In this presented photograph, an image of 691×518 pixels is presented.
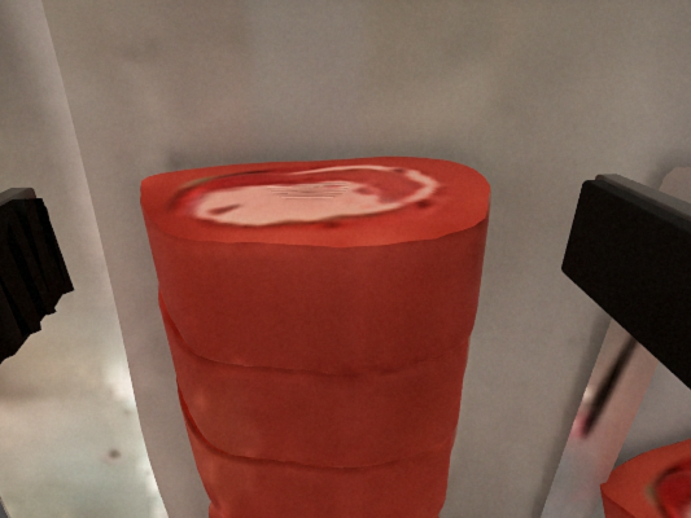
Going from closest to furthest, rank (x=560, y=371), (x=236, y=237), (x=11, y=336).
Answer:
1. (x=11, y=336)
2. (x=236, y=237)
3. (x=560, y=371)

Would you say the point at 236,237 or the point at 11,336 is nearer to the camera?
the point at 11,336

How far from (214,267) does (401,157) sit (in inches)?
3.08

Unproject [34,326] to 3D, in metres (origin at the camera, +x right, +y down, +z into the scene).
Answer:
(-0.052, 0.011, 0.071)

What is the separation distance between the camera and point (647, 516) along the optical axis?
195 millimetres

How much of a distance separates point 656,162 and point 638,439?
140 millimetres

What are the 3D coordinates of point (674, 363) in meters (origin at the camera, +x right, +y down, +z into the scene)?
(0.045, 0.014, 0.063)

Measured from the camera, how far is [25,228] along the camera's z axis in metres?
0.070

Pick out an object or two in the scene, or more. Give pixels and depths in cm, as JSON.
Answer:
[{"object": "red food slice", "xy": [339, 247], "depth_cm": 8.1}]

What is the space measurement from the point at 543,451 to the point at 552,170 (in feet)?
0.462

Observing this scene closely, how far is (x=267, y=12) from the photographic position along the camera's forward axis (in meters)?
0.125

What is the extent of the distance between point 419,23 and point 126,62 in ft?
0.285

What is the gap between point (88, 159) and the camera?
135 mm

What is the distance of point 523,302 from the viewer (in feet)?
0.580

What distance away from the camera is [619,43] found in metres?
0.137

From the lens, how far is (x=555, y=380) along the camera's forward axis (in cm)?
19.6

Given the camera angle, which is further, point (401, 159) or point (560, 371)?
point (560, 371)

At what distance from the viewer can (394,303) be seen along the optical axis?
0.088m
